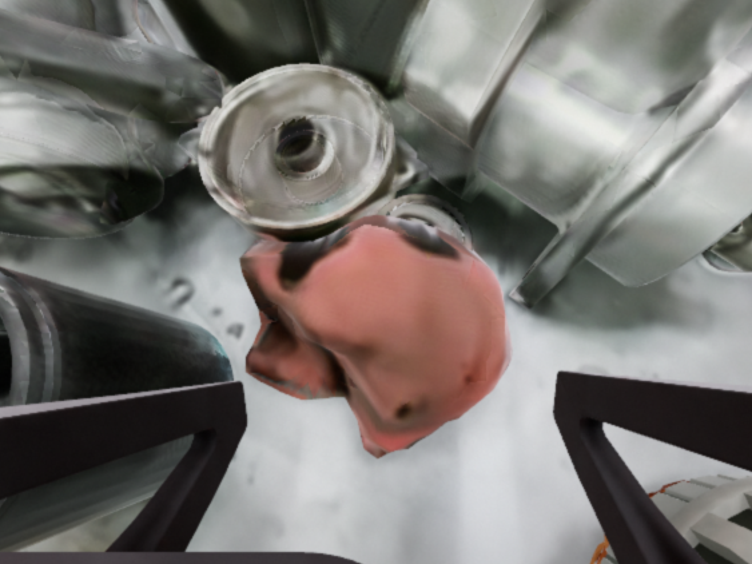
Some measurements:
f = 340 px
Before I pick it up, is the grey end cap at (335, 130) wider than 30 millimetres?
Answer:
Yep
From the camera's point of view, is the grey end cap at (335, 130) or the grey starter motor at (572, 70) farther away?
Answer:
The grey end cap
